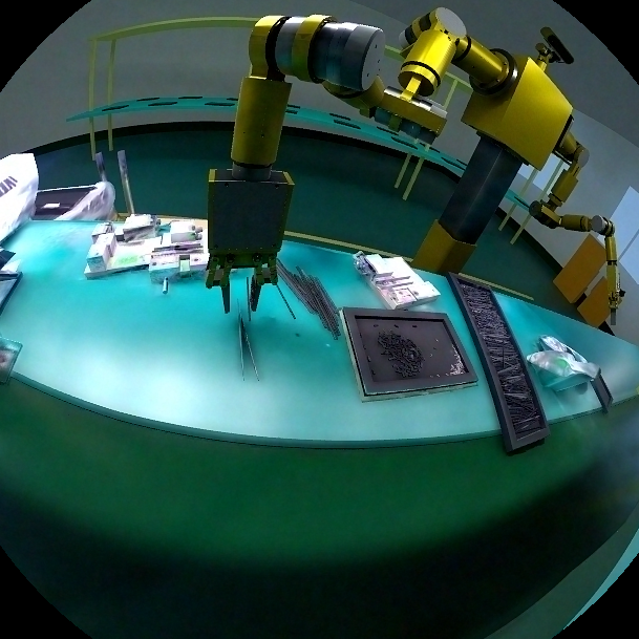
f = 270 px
> Range to the long dark grey tray at (501, 400) (mm)? Answer in JSON.
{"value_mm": 430}
> What distance is the white jig at (182, 242) from the camera at (mm)? Answer in JSON.
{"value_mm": 481}
> Which is closer to where the photo was taken from, the spot at pixel (296, 304) or the small dark grey tray at (384, 377)? Answer in JSON.
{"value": "small dark grey tray at (384, 377)"}
> If I'm looking through this camera, how far away is the spot at pixel (616, 382) (mm)? Answer in JSON.
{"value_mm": 667}
> Tell me the distance between the camera and the spot at pixel (350, 340). (Unit: mm) Answer in JSON.
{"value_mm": 455}
> I need to know which of the bag at (558, 375) and the spot at pixel (442, 463) is farther from the camera. Answer in JSON.
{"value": "bag at (558, 375)"}
